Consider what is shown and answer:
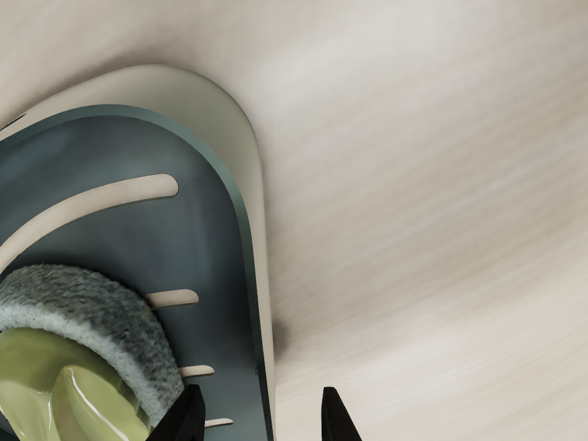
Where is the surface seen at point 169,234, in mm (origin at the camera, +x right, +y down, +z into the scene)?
(-37, 4, 107)

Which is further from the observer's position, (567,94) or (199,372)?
(199,372)

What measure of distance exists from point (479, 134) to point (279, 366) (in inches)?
4.30

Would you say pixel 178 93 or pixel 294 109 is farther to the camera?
pixel 294 109

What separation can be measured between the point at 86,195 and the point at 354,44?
0.284ft

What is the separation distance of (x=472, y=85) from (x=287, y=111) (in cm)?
4.9

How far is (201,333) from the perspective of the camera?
128 millimetres

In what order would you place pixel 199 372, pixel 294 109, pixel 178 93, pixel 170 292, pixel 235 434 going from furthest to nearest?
1. pixel 235 434
2. pixel 199 372
3. pixel 170 292
4. pixel 294 109
5. pixel 178 93

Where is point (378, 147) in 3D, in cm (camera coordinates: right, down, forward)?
(2.2, -1.9, 9.6)

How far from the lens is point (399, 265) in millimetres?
115

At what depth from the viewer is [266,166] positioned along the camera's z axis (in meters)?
0.10

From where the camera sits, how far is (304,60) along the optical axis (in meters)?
0.09

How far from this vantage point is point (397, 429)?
168 mm

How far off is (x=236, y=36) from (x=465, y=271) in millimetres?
100

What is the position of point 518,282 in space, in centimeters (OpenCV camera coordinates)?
(8.2, 2.2, 12.0)

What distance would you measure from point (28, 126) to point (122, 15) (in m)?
0.04

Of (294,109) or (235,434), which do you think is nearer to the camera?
(294,109)

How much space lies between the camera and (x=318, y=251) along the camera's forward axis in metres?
0.11

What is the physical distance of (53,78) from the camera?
8.4 cm

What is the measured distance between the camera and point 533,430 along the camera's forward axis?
18.6 cm

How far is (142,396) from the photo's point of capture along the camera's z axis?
0.359ft

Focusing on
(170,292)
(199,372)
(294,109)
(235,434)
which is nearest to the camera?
(294,109)
